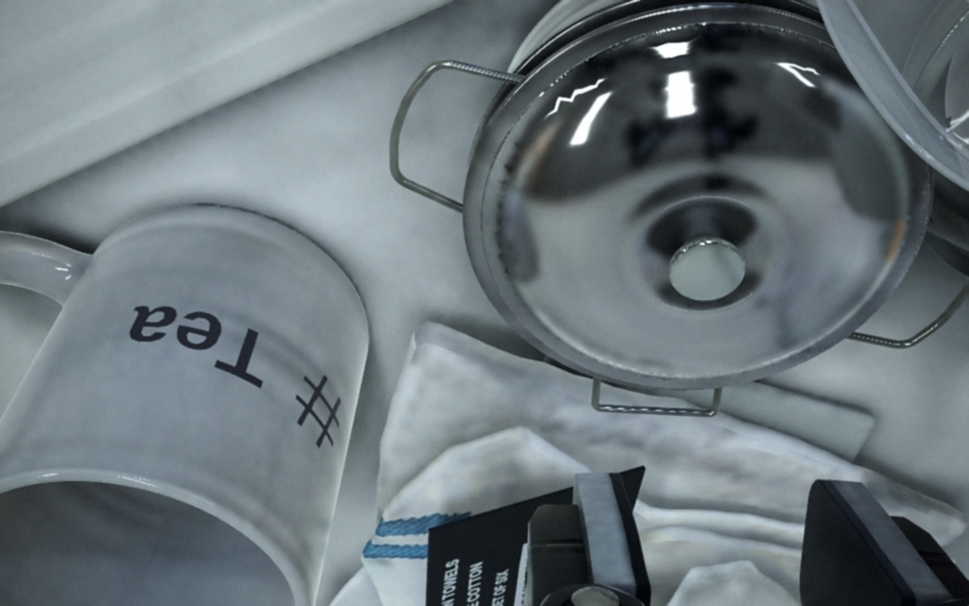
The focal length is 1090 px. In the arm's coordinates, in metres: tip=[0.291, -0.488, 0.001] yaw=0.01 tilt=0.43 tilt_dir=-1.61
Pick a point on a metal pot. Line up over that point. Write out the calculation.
Metal pot: at (563, 60)
Going straight down, the gripper lands at: (673, 262)
Error right in the picture ~ -0.025 m
Error up in the picture ~ 0.035 m
Picture right, in the arm's axes = (cos(yaw), sin(yaw)) = (cos(0.01), sin(0.01)) = (1.000, 0.010)
Picture up, in the arm's axes = (-sin(yaw), cos(yaw)) = (-0.010, 1.000)
Move = error right * picture right + error up * picture up = -0.025 * (1.000, 0.010) + 0.035 * (-0.010, 1.000) = (-0.025, 0.035) m
Target = tip + move = (0.291, -0.488) + (-0.025, 0.035) = (0.266, -0.453) m
Distance to move = sqrt((-0.025)**2 + 0.035**2) = 0.043 m
Already lined up (within 0.02 m)? 0.043 >= 0.02, so no
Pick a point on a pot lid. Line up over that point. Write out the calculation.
Pot lid: at (794, 181)
Going straight down, the gripper lands at: (673, 262)
Error right in the picture ~ 0.022 m
Error up in the picture ~ 0.016 m
Picture right, in the arm's axes = (cos(yaw), sin(yaw)) = (cos(0.01), sin(0.01)) = (1.000, 0.010)
Picture up, in the arm's axes = (-sin(yaw), cos(yaw)) = (-0.010, 1.000)
Move = error right * picture right + error up * picture up = 0.022 * (1.000, 0.010) + 0.016 * (-0.010, 1.000) = (0.022, 0.016) m
Target = tip + move = (0.291, -0.488) + (0.022, 0.016) = (0.313, -0.472) m
Distance to move = sqrt(0.022**2 + 0.016**2) = 0.027 m
Already lined up (within 0.02 m)? 0.027 >= 0.02, so no
